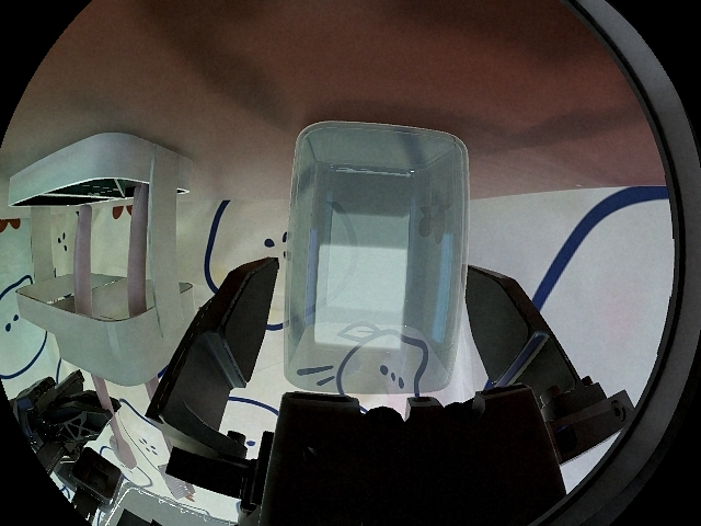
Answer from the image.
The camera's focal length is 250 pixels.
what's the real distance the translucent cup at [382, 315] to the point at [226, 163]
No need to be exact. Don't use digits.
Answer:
five inches
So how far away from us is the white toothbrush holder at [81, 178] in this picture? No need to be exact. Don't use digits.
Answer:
two inches
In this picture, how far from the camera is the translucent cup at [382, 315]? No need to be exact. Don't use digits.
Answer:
three inches
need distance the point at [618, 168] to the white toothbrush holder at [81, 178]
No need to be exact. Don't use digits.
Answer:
nine inches
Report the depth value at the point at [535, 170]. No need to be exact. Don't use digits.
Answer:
four inches
